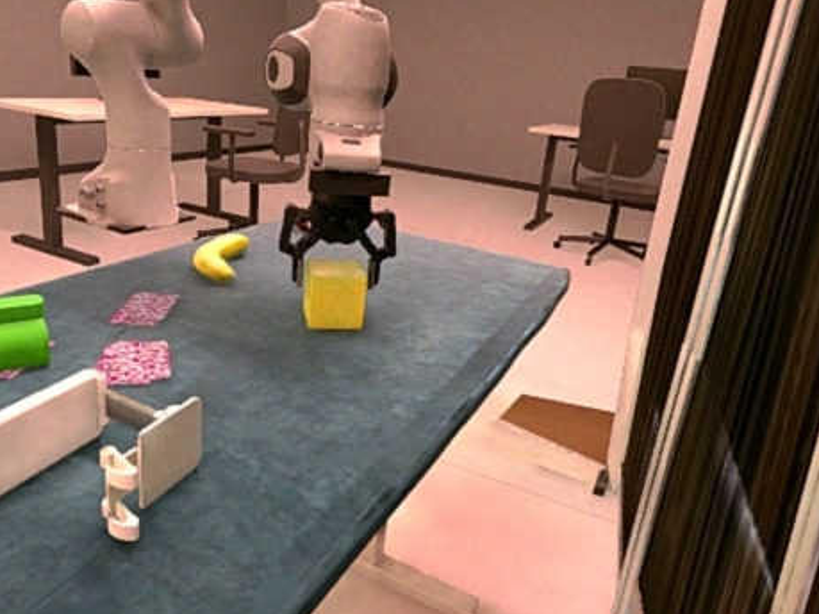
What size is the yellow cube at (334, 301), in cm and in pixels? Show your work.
True span ≈ 8.9 cm
Edges: (333, 328), (337, 260)
Apparent span = √((337 − 333)² + (328 − 260)²) = 68 px
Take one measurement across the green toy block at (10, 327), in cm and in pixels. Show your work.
True span ≈ 7.6 cm
Edges: (6, 298), (16, 369)
Apparent span = √((16 − 6)² + (369 − 298)²) = 72 px
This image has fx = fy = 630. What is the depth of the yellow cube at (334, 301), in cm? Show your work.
Depth = focal length × true span / apparent span = 630 × 8.9 / 68 = 82.5 cm
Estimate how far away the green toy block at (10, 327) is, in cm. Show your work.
Depth = focal length × true span / apparent span = 630 × 7.6 / 72 = 66.5 cm
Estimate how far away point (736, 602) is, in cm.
75.8
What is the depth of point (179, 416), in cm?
47.4
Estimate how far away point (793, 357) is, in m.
0.695
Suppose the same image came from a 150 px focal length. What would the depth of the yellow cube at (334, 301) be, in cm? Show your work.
Depth = focal length × true span / apparent span = 150 × 8.9 / 68 = 19.6 cm
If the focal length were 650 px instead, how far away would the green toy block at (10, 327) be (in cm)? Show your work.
Depth = focal length × true span / apparent span = 650 × 7.6 / 72 = 68.6 cm
